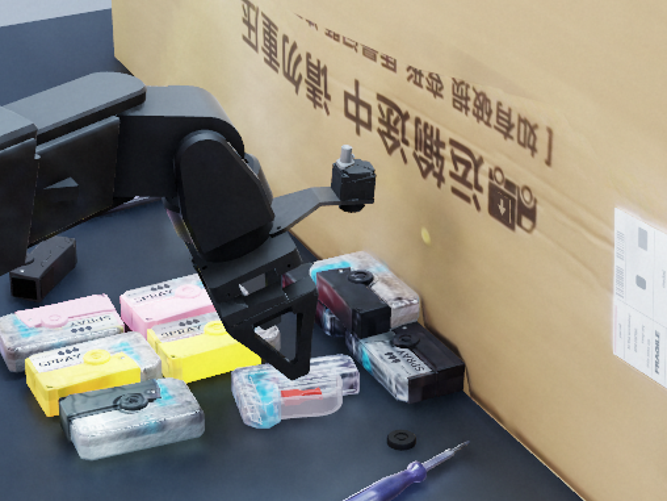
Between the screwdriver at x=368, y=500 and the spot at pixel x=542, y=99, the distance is 0.3 m.
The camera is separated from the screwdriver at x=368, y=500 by 1.2 m.
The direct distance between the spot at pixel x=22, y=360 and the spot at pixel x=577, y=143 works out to 0.5 m.
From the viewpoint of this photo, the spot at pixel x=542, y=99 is 1.2 m away.
